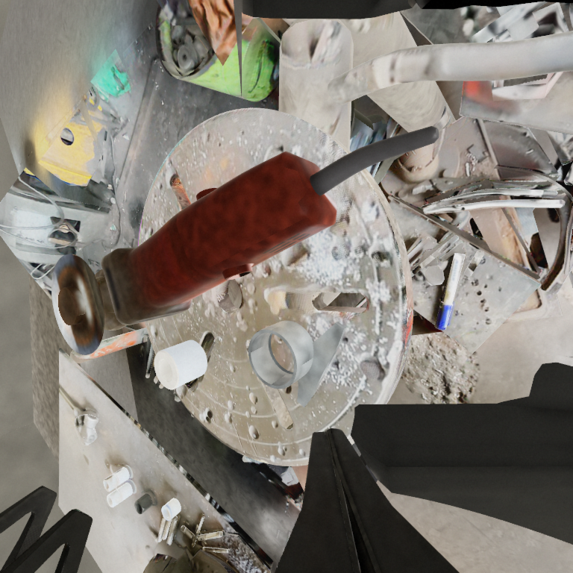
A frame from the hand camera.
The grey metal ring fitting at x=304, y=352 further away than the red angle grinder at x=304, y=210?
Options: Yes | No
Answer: Yes
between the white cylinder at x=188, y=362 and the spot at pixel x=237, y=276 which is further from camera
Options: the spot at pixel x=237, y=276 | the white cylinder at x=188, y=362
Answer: the white cylinder at x=188, y=362
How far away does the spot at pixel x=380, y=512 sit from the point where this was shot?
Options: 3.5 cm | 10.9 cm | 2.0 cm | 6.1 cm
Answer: 6.1 cm
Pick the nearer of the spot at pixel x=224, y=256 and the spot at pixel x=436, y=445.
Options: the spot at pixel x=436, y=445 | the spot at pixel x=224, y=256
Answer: the spot at pixel x=436, y=445
